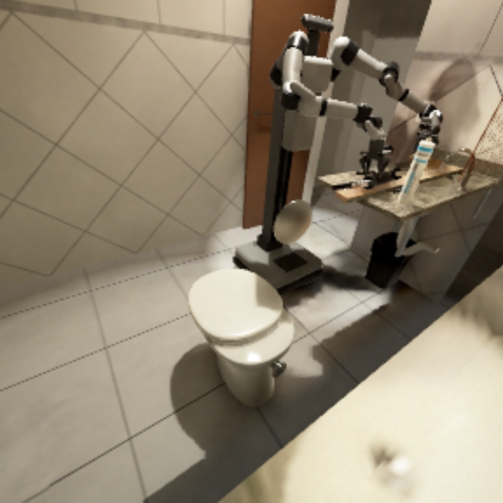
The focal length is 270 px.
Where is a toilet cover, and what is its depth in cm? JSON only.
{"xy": [241, 315], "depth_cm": 113.0}
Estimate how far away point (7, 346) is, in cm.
137.6
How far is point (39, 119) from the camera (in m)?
1.405
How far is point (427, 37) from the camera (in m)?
1.556
